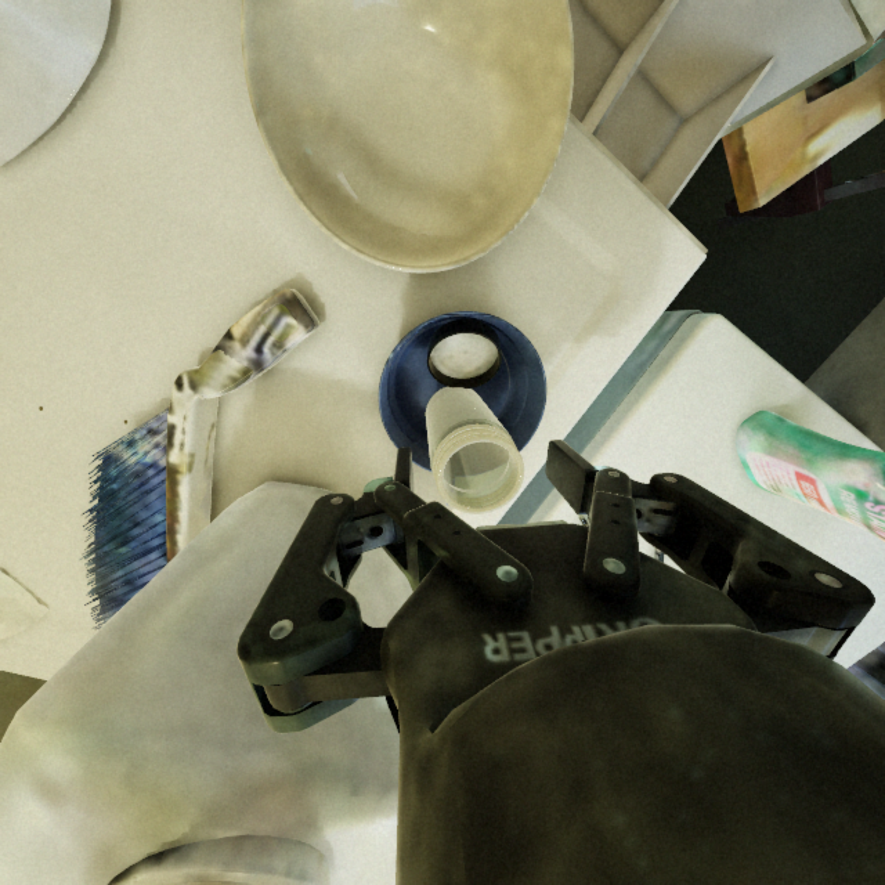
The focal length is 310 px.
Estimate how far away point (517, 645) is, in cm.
6.3
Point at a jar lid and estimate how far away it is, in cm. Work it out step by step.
Pixel: (479, 347)
Edges: (427, 353), (501, 353)
Apparent span = 501 - 427 = 74 px
True span ≈ 5.1 cm
Distance from the camera = focal length · true span / apparent span = 310 · 5.1 / 74 = 21.4 cm
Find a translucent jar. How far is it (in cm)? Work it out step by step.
Pixel: (470, 430)
Edges: (431, 468), (505, 431)
Apparent span = √((505 - 431)² + (468 - 431)²) = 83 px
True span ≈ 4.2 cm
Distance from the camera = focal length · true span / apparent span = 310 · 4.2 / 83 = 15.7 cm
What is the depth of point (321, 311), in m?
0.22
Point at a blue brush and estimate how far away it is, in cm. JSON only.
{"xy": [155, 522], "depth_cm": 23.5}
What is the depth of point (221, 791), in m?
0.10
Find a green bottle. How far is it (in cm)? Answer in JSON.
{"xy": [819, 480], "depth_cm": 30.2}
